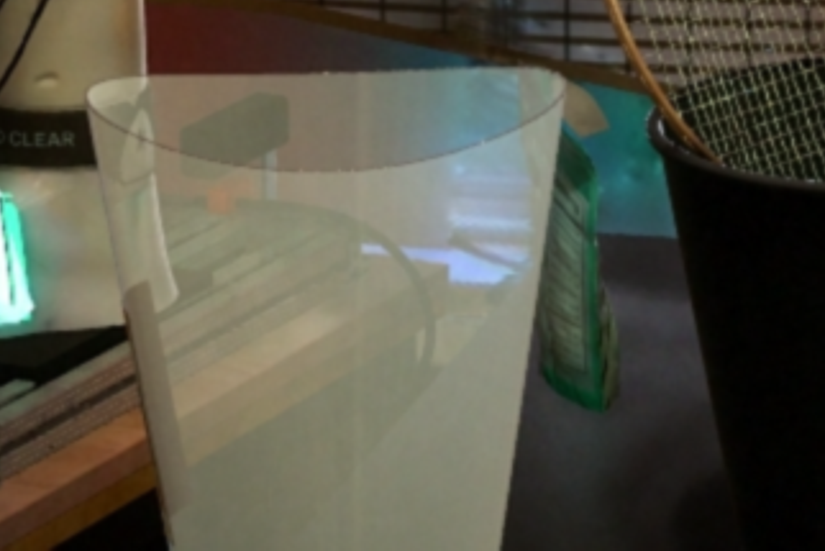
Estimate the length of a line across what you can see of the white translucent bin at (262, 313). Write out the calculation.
True size ≈ 21.3 cm
Opposite edges: (123, 308), (534, 308)
Apparent size = 534 - 123 = 411 px
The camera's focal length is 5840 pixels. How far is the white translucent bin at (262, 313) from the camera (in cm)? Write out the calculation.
Depth = focal length · true size / apparent size = 5840 · 21.3 / 411 = 302.7 cm
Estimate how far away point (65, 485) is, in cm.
348.0
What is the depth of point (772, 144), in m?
3.188
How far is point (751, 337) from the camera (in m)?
3.150
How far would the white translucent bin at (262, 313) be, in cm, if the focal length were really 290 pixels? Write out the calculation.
Depth = focal length · true size / apparent size = 290 · 21.3 / 411 = 15.0 cm
